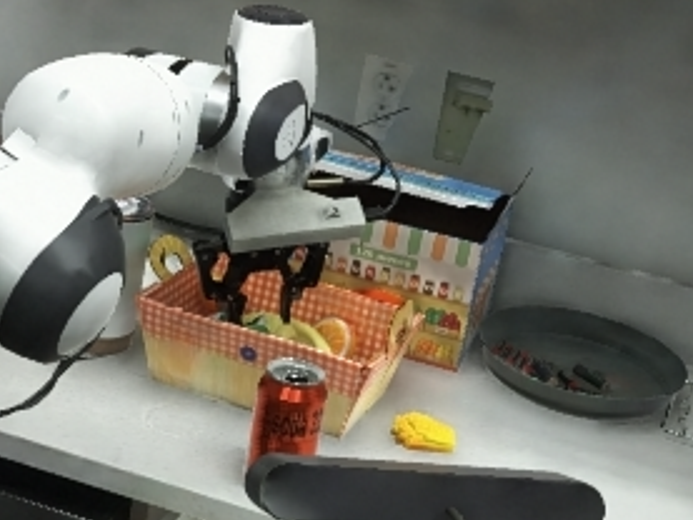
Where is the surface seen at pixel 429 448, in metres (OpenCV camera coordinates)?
(0.084, 0.193, 1.562)

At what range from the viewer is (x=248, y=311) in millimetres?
1709

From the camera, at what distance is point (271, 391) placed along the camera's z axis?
1388 mm

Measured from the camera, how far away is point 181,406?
1566 millimetres

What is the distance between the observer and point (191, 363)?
5.169ft

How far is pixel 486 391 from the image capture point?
68.00 inches

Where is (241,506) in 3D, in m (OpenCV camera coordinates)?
(-0.098, 0.228, 1.405)

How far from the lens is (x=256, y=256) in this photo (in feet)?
5.046

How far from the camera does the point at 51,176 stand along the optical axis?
3.369 feet

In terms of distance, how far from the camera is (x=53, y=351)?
1.000 meters

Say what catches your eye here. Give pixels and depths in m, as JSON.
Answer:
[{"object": "dark gray round pan", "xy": [536, 333], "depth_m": 1.890}]
